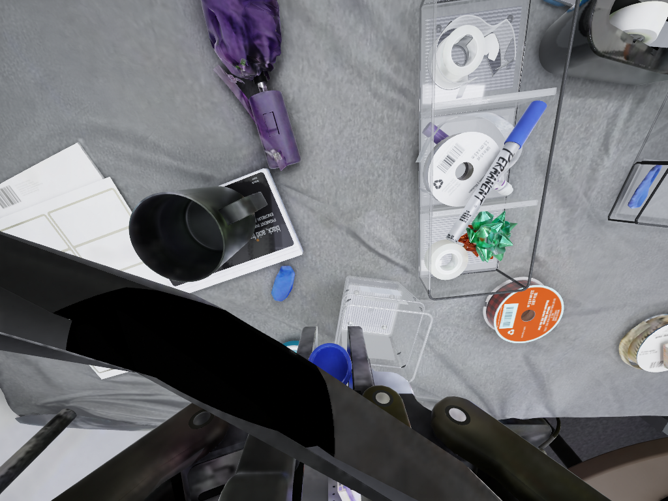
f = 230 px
In this photo, of the purple umbrella at 237,41 and the red ribbon spool at 510,318, the one closer to the camera is the purple umbrella.
The purple umbrella at 237,41 lies at a distance from the red ribbon spool at 510,318 of about 47.5 cm.
Between the black mug at 178,249 and the surface at 555,224, the distance is 48.2 cm.
Between the surface at 137,8 and the surface at 555,224, the one more in the foreground is the surface at 137,8.
Between the black mug at 178,249 and the surface at 411,266, the more distant from the lens is the surface at 411,266.
The distance from the camera to the white tape roll at 464,30 is 23.6 cm.
From the camera's viewpoint, the farther of the surface at 131,134 and the surface at 12,378 is the surface at 12,378.
